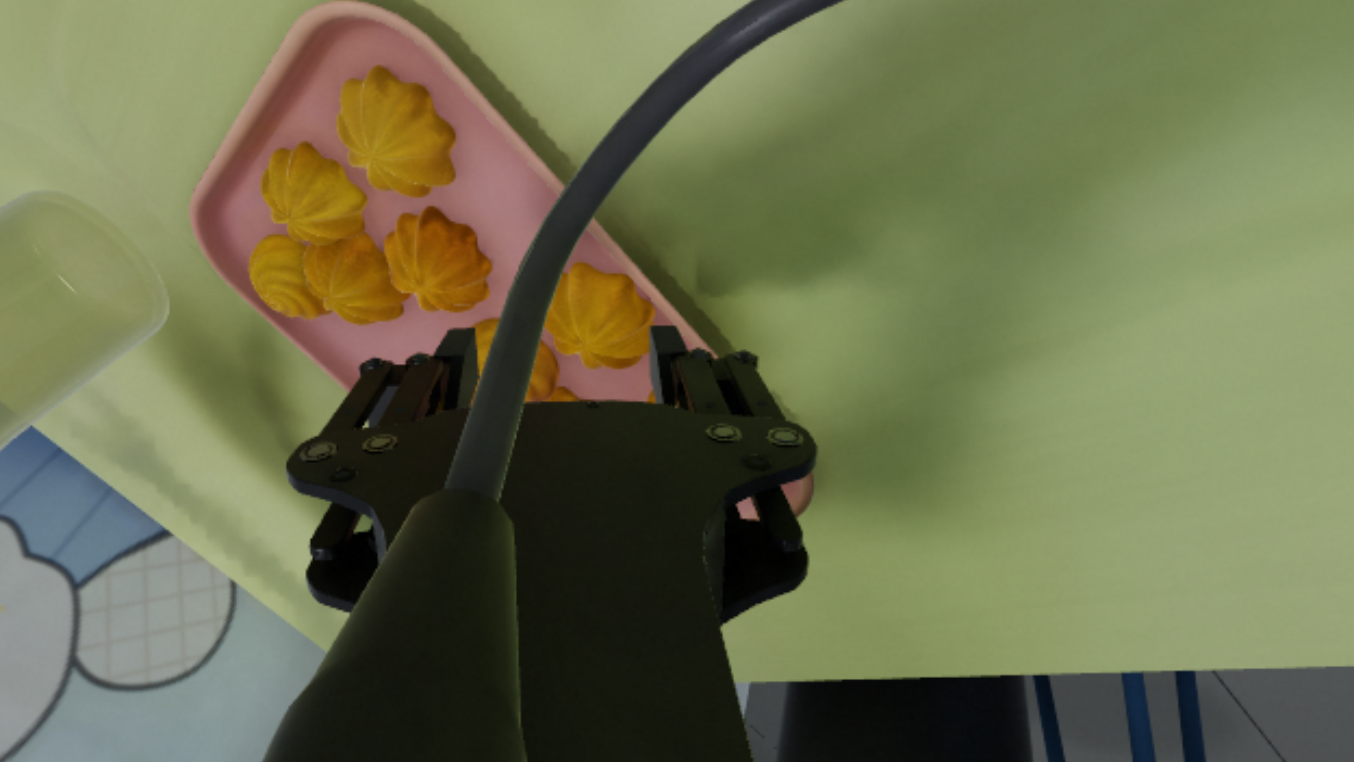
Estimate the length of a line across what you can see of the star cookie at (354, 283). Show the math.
Physical size ≈ 3.5 cm
Edges: (329, 245), (379, 321)
Size in the image = √((379 − 329)² + (321 − 245)²) = 91 px
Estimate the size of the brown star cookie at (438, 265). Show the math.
Physical size ≈ 3.6 cm
Edges: (438, 208), (438, 310)
Size in the image = 310 − 208 = 102 px
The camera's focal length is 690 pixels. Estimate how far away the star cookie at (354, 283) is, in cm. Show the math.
Distance from the camera = focal length × physical size / size in the image = 690 × 3.5 / 91 = 26.5 cm
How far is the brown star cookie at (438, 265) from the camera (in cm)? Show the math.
Distance from the camera = focal length × physical size / size in the image = 690 × 3.6 / 102 = 24.4 cm
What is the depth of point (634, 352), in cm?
22.8
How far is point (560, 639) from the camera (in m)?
0.08
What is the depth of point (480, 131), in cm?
21.2
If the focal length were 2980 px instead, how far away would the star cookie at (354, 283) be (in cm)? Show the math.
Distance from the camera = focal length × physical size / size in the image = 2980 × 3.5 / 91 = 114.6 cm
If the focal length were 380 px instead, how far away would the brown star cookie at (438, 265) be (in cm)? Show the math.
Distance from the camera = focal length × physical size / size in the image = 380 × 3.6 / 102 = 13.4 cm
